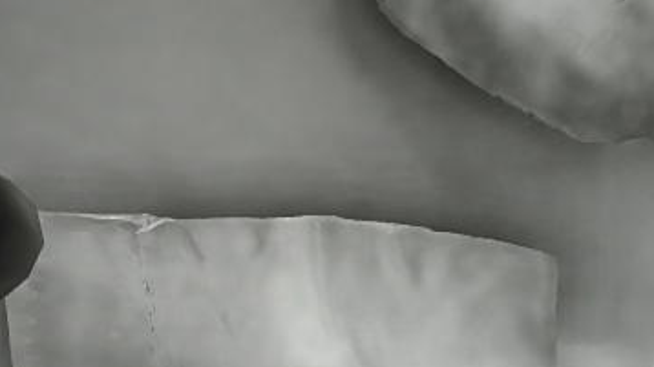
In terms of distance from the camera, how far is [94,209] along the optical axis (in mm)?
197

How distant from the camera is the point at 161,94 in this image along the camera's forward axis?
18.7cm

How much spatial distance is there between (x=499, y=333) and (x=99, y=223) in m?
0.048

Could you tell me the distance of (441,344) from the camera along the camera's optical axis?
7.67 inches

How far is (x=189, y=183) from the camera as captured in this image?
195mm

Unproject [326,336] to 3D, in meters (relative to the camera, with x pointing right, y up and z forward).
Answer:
(0.000, -0.018, 0.199)

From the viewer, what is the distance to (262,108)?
0.188 m

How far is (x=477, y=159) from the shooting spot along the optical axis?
19.3 centimetres

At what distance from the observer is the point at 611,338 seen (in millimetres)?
210

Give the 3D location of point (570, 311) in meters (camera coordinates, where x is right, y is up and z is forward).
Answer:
(0.030, -0.016, 0.207)

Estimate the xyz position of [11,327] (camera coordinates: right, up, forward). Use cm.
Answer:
(-3.9, -1.8, 20.3)

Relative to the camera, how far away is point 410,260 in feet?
0.626

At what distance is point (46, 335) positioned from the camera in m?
0.203
